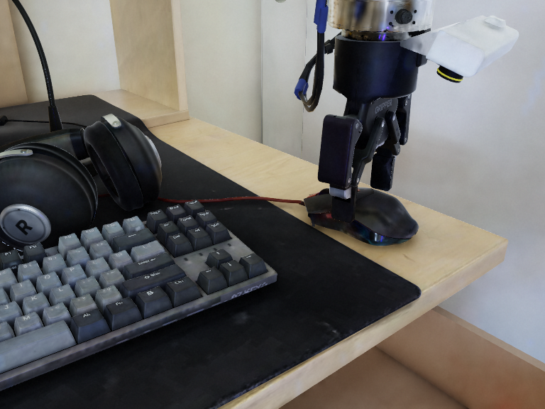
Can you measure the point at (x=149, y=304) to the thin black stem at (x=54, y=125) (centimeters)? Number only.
37.9

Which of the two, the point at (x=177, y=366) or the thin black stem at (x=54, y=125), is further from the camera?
thin black stem at (x=54, y=125)

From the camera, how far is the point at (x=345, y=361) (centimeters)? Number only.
38.4

